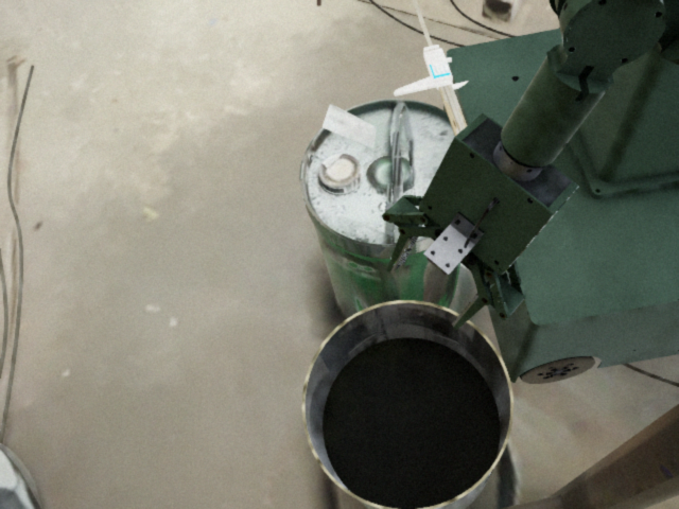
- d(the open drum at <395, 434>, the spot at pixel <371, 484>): 0.09m
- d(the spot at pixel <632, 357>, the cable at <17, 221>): 1.31m
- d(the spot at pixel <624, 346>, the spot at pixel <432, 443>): 0.34m
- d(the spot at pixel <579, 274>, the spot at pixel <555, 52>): 0.57m
